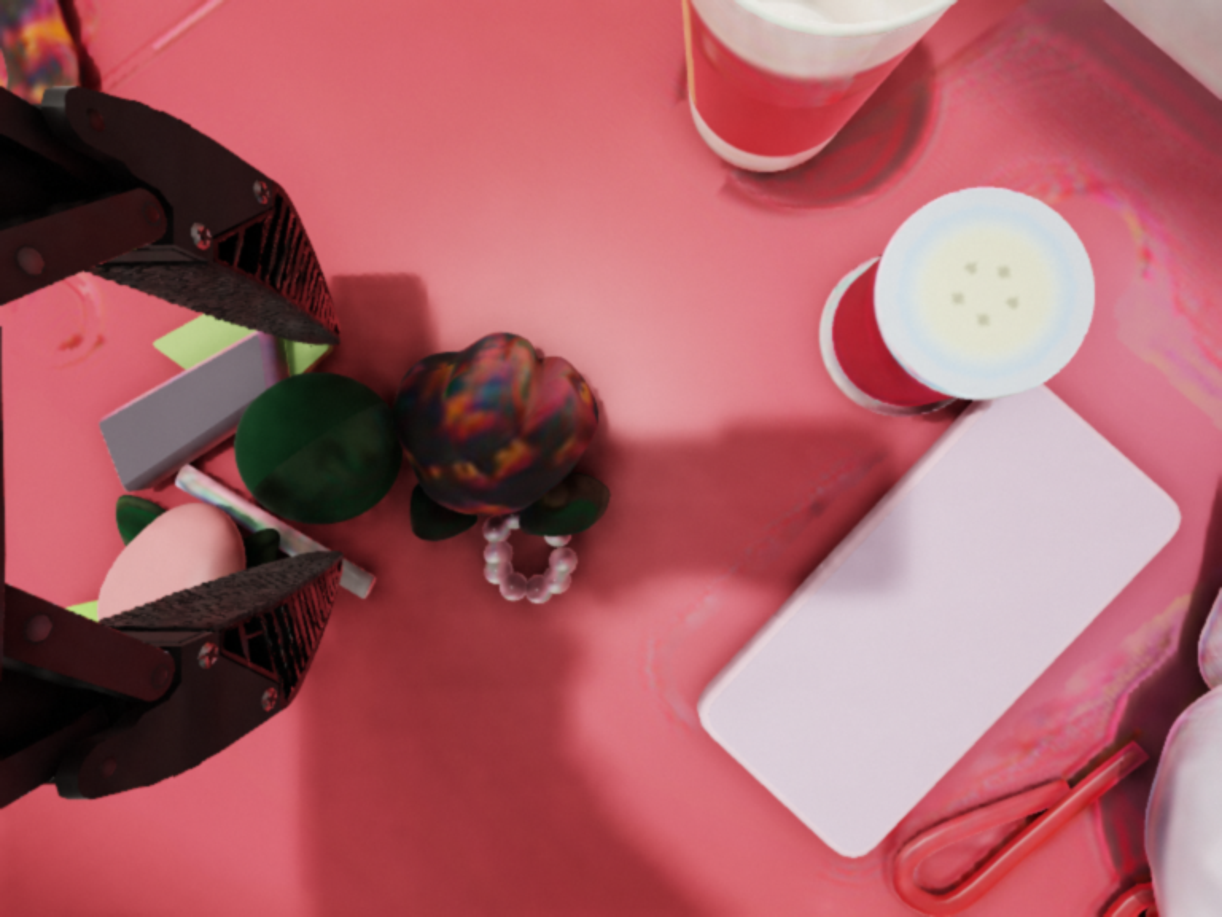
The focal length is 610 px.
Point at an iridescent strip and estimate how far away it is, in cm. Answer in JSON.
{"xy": [220, 497], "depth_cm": 19.8}
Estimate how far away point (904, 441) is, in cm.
19.5
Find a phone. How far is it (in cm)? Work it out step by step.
Pixel: (839, 715)
Edge pixels: (770, 791), (1102, 437)
Size in pixels = √((1102 − 770)² + (791 − 437)²) = 485 px
Actual size ≈ 14.6 cm
Depth = focal length × actual size / size in pixels = 610 × 14.6 / 485 = 18.4 cm
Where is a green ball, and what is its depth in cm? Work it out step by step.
Pixel: (322, 435)
Edge pixels: (318, 372), (318, 523)
Size in pixels = 523 − 372 = 151 px
Actual size ≈ 4.3 cm
Depth = focal length × actual size / size in pixels = 610 × 4.3 / 151 = 17.4 cm
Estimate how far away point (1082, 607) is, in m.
0.183
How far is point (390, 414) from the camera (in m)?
0.181
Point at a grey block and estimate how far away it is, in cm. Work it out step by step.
Pixel: (190, 430)
Edge pixels: (113, 460), (287, 362)
Size in pixels = √((287 − 113)² + (460 − 362)²) = 200 px
Actual size ≈ 6.3 cm
Depth = focal length × actual size / size in pixels = 610 × 6.3 / 200 = 19.2 cm
